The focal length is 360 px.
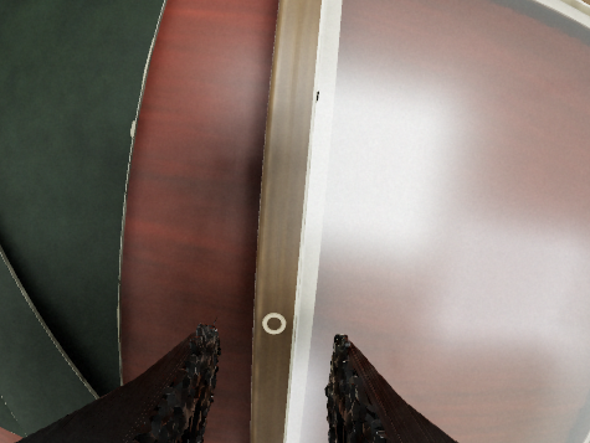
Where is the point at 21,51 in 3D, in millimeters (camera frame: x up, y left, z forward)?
(75, 118, 111)

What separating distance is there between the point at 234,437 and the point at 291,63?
159 mm

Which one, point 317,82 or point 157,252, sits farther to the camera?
point 157,252

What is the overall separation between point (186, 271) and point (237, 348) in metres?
0.038

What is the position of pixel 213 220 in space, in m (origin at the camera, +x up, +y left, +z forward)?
(0.001, 0.030, 0.130)

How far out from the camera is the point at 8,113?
0.115m

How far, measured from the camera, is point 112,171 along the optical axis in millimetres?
122

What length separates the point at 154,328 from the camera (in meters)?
0.136

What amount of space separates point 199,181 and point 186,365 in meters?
0.075

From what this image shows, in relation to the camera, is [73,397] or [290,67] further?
[73,397]

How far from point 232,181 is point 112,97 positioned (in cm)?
5.8

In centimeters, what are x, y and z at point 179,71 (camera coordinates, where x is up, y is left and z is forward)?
(5.6, 4.3, 12.0)

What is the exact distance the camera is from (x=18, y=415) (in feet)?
0.416

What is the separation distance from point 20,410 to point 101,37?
179 mm

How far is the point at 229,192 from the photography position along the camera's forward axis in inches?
5.07

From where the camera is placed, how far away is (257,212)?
13.0 centimetres

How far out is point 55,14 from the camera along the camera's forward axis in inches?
4.30

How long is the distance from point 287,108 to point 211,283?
0.235 ft

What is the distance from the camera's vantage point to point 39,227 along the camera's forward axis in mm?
124

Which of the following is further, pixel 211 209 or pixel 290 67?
pixel 211 209

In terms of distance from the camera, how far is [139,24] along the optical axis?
0.113 m
